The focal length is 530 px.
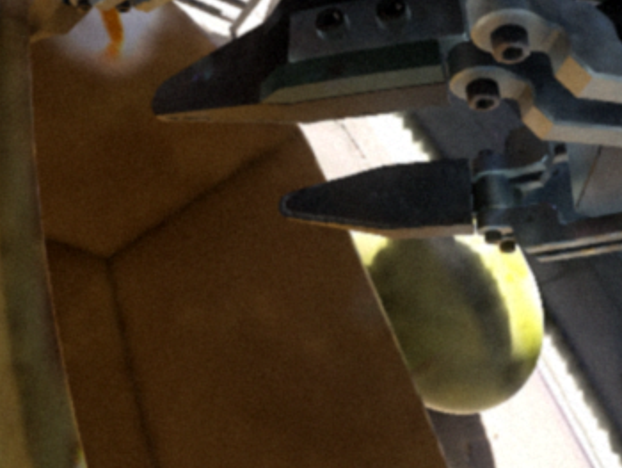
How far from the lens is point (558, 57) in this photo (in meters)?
0.063

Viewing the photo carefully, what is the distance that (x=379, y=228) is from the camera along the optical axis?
0.156 meters

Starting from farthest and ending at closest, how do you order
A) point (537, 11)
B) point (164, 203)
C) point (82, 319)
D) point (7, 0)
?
1. point (164, 203)
2. point (82, 319)
3. point (7, 0)
4. point (537, 11)

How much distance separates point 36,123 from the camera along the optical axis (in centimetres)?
38.9

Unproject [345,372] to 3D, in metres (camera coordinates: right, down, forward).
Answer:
(0.031, 0.120, 0.454)

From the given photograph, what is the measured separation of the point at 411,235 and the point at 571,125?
0.299 feet

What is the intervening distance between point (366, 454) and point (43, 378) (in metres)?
0.368

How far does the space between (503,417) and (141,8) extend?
2.794 feet

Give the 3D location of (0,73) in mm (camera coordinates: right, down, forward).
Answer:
(-99, -52, 146)

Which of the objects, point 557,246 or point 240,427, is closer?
point 557,246

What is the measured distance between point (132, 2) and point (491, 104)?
0.125m

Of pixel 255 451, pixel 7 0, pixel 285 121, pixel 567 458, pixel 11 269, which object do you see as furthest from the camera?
pixel 567 458

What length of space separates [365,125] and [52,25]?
3.332 feet

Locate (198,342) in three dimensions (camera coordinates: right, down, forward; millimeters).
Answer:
(-112, 109, 519)

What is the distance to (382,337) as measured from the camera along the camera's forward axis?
0.451 metres

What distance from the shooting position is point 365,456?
0.425 metres

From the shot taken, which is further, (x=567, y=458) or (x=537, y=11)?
(x=567, y=458)

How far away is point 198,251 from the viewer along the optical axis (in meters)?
0.551

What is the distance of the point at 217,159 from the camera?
53.1 centimetres

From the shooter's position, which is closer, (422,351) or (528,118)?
(528,118)

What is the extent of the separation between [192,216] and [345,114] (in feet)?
1.625

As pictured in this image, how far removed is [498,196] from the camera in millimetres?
148

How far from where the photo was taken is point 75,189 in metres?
0.477
